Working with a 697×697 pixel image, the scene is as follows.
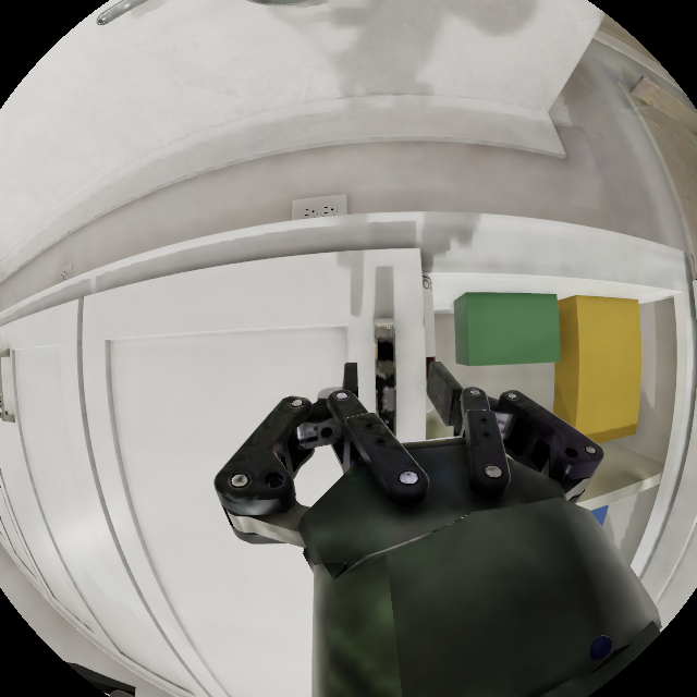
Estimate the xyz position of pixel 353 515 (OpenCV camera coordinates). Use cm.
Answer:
(0.1, 4.4, 6.7)

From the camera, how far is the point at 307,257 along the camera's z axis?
211 mm

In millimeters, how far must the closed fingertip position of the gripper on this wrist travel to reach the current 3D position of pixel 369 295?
64

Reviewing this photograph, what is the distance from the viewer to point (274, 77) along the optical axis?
1.412 feet

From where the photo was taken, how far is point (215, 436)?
23.1 cm

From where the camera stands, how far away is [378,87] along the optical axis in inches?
18.89

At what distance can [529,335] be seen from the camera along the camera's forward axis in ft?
0.93

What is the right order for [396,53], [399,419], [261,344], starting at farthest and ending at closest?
[396,53] > [261,344] > [399,419]

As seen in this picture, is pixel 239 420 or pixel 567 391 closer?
pixel 239 420

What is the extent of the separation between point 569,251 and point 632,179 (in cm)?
74.1

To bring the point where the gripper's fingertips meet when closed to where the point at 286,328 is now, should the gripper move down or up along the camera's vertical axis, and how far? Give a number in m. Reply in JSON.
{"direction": "up", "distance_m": 0.031}

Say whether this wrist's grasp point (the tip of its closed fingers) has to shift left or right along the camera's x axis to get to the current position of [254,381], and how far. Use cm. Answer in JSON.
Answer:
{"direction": "left", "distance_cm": 10.2}

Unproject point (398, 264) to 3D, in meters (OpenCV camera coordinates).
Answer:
(0.036, -0.061, 0.203)

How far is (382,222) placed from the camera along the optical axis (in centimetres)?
22.5

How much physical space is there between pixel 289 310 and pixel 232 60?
24.25 inches

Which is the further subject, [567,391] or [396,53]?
[396,53]

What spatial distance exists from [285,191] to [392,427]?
0.56 metres

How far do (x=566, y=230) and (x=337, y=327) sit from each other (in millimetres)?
234

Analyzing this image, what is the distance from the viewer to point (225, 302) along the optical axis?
220mm

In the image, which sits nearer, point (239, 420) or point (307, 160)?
point (239, 420)

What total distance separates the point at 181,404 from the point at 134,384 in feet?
0.23

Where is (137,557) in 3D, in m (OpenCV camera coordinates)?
(-0.279, 0.276, 0.243)

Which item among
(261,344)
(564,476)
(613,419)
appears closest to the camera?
(564,476)

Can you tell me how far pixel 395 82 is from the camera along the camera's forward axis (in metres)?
0.46

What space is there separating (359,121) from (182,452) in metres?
0.69

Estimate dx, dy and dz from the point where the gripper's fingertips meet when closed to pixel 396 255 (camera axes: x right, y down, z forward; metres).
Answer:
(0.009, -0.083, 0.031)

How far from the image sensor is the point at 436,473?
0.268 feet
